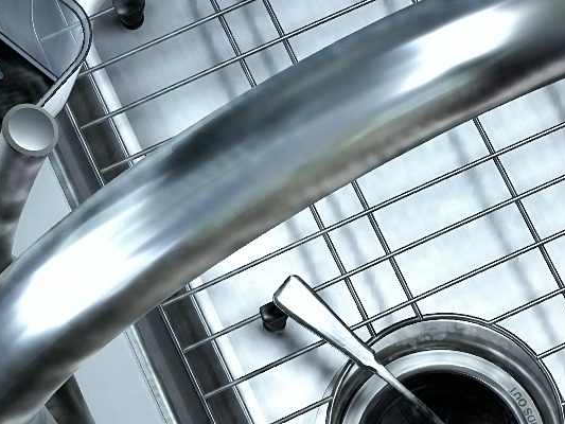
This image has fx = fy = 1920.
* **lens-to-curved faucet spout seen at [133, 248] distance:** 40.3 cm
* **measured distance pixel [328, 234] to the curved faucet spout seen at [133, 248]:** 61.1 cm
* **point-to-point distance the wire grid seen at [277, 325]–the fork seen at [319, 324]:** 2.9 cm
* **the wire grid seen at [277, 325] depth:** 100.8 cm
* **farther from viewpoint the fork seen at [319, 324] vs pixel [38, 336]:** the fork seen at [319, 324]
